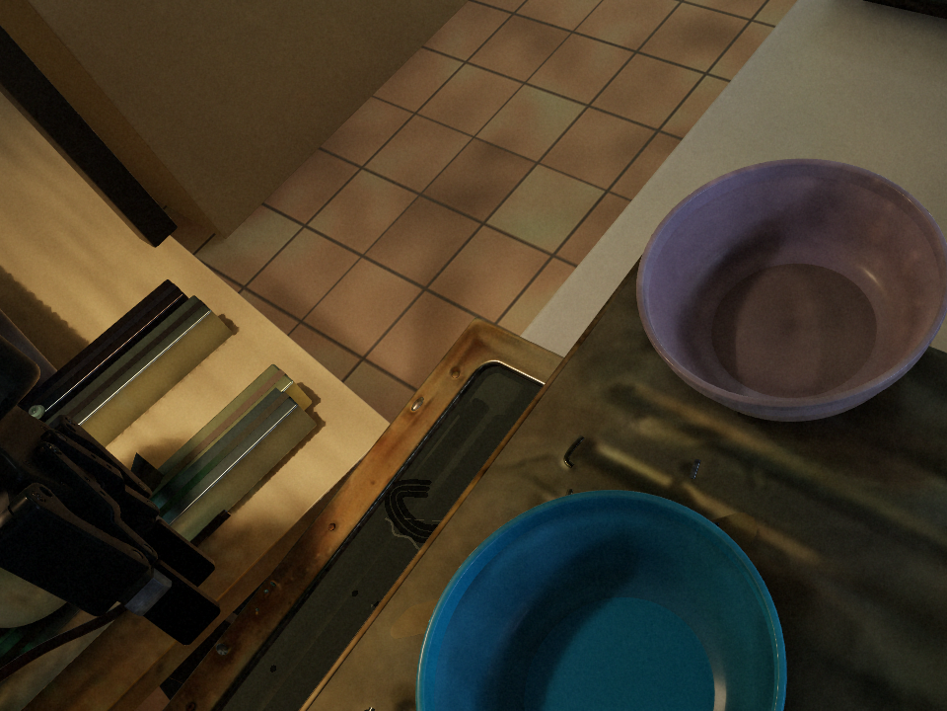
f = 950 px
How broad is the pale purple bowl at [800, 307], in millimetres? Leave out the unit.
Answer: 118
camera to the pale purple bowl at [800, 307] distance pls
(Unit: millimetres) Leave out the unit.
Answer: 395
